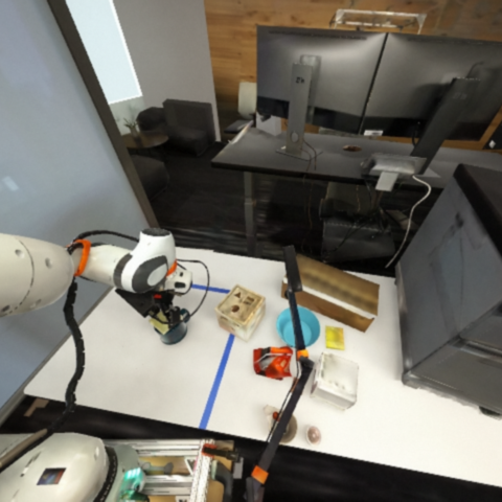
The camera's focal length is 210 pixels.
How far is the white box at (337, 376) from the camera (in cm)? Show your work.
Actual span ≈ 16.7 cm
Endpoints: (327, 405), (345, 358)
Apparent span = √((345 - 327)² + (405 - 358)²) = 50 px
Depth = focal length × actual span / apparent span = 210 × 16.7 / 50 = 70.1 cm
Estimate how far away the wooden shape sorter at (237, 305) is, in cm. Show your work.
Actual span ≈ 10.9 cm
Endpoints: (232, 315), (247, 292)
Apparent span = √((247 - 232)² + (315 - 292)²) = 27 px
Depth = focal length × actual span / apparent span = 210 × 10.9 / 27 = 84.8 cm
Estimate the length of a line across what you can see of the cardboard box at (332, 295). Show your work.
Actual span ≈ 22.0 cm
Endpoints: (325, 315), (342, 271)
Apparent span = √((342 - 325)² + (315 - 271)²) = 47 px
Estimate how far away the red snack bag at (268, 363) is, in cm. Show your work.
Actual span ≈ 13.2 cm
Endpoints: (253, 363), (289, 363)
Apparent span = 289 - 253 = 36 px
Depth = focal length × actual span / apparent span = 210 × 13.2 / 36 = 77.0 cm
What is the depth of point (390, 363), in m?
0.844
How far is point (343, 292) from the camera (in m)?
0.908
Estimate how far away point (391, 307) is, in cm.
103.1
